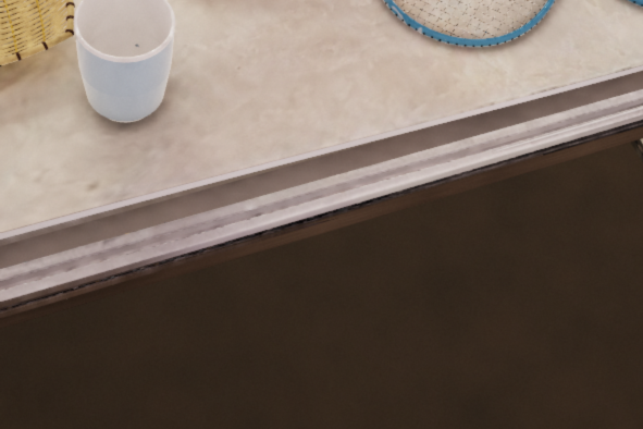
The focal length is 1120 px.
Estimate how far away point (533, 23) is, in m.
1.167
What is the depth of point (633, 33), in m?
1.204
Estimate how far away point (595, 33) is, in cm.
119.3
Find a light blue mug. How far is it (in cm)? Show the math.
Pixel: (137, 15)
Opposite edges: (78, 58), (174, 34)
Apparent span = sqrt((174 - 78)^2 + (58 - 34)^2) = 99 px
Real span: about 8.3 cm
Depth = focal length * real span / apparent span = 1120 * 8.3 / 99 = 93.9 cm
